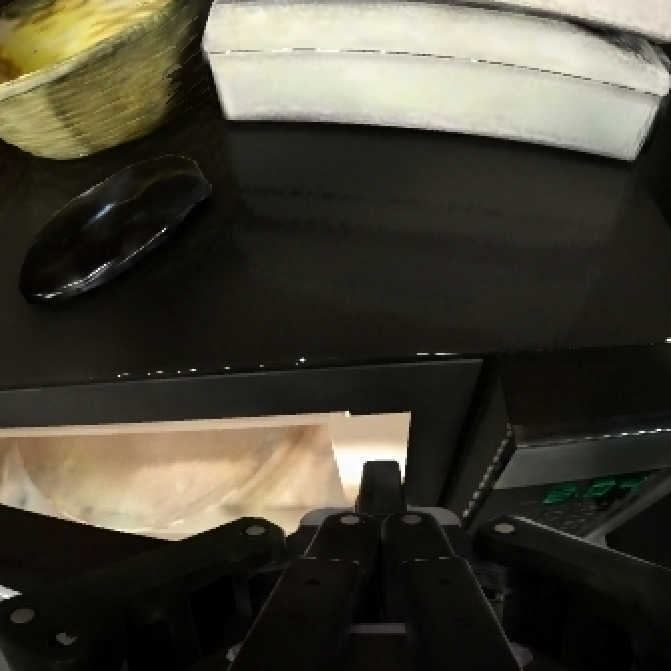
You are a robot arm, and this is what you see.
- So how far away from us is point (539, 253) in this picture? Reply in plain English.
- Depth: 17.4 cm.
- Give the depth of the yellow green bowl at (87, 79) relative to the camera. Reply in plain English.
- About 18.0 cm from the camera.
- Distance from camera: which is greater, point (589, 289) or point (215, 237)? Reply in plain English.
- Point (215, 237) is further.
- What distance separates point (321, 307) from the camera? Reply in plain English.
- Roughly 16.6 cm from the viewpoint.
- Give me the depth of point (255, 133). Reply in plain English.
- Point (255, 133) sits about 23.1 cm away.
